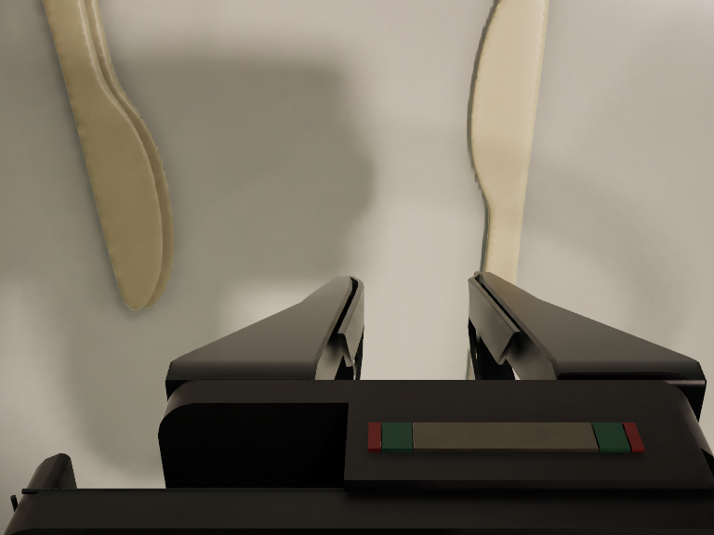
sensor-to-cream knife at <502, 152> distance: 0.246 meters.
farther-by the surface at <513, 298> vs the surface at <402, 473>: 0.061 meters.
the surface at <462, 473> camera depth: 0.105 meters.
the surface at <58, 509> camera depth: 0.104 meters.
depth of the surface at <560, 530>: 0.100 meters.
